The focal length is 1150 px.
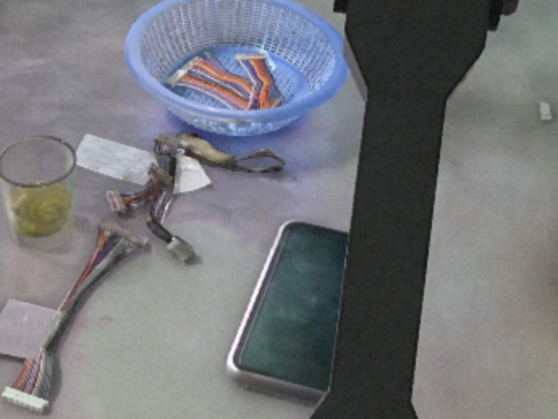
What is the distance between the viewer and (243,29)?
42.29 inches

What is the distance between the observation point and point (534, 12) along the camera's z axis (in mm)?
1131

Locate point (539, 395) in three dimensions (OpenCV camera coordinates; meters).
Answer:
(0.175, 0.125, 0.771)

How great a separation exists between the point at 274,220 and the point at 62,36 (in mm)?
304

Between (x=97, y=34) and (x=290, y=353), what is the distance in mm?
420

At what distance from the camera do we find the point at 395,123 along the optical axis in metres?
0.554

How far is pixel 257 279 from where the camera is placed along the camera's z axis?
83.5cm

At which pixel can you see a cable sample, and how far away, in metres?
[204, 146], 0.921 metres

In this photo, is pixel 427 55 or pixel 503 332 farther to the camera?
pixel 503 332

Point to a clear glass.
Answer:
[25, 193]

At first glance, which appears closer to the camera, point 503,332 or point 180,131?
point 503,332

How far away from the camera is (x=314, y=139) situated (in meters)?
0.959

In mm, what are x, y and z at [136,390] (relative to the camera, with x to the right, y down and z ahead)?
(-93, 118, 753)

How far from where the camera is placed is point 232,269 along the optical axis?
0.841 m

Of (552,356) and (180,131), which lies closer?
(552,356)

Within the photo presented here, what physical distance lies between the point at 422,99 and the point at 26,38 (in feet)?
1.904

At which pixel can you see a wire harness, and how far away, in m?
(225, 93), 0.987 m

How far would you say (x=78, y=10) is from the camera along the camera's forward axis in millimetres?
1080

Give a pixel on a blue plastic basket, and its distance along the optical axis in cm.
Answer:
(143,73), 93.5 cm

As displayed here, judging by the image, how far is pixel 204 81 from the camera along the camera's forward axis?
0.996m

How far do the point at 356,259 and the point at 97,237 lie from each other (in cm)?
33.7
